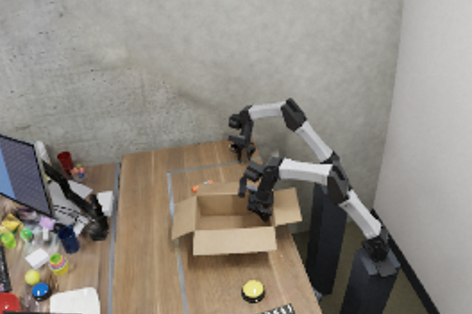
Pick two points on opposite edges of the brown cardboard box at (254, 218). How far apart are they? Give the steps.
Actual size ~ 51.5 cm
Opposite edges: (173, 218), (302, 218)
Size in pixels = 302 - 173 = 129 px
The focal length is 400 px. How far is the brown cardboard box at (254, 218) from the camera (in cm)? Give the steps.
Distance from the camera = focal length * actual size / size in pixels = 400 * 51.5 / 129 = 159.7 cm
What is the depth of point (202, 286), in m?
1.412
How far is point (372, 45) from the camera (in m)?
2.101
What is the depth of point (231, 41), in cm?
197.0
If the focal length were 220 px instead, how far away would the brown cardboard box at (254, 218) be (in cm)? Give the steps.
Distance from the camera = focal length * actual size / size in pixels = 220 * 51.5 / 129 = 87.8 cm
